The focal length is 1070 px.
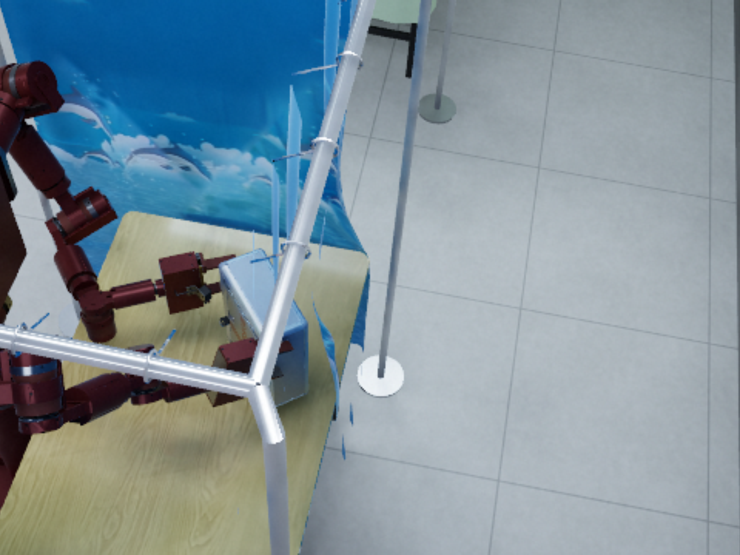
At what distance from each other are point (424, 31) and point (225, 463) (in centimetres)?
97.1

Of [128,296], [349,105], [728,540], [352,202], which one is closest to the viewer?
[128,296]

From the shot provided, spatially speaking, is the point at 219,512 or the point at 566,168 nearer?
the point at 219,512

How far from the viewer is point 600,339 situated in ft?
10.987

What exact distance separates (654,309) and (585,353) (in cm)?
30.0

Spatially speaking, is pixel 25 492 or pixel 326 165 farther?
pixel 25 492

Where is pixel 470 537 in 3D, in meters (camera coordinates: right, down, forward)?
(0.279, 0.717, 2.960)

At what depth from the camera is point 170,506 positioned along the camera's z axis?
2.190 m

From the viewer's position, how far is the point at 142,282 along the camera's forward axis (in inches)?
85.96

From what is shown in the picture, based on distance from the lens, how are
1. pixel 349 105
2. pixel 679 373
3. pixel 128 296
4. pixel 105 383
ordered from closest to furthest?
1. pixel 105 383
2. pixel 128 296
3. pixel 679 373
4. pixel 349 105

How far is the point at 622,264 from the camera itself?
3521 mm

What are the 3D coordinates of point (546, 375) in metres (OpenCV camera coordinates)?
(0.538, 0.298, 3.266)

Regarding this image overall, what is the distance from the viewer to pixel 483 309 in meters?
3.392

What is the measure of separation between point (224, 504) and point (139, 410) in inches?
11.32

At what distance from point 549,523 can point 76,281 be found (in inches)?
59.33

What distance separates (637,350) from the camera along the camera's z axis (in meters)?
3.333

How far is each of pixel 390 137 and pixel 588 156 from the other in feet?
2.297

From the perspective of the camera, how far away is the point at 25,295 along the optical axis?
3333mm

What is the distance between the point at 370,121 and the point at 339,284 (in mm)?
1425

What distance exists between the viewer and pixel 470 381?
324.0 centimetres

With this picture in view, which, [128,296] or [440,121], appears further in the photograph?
[440,121]

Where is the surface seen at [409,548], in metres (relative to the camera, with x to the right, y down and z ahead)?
(0.108, 0.739, 2.934)

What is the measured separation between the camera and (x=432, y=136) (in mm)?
3798
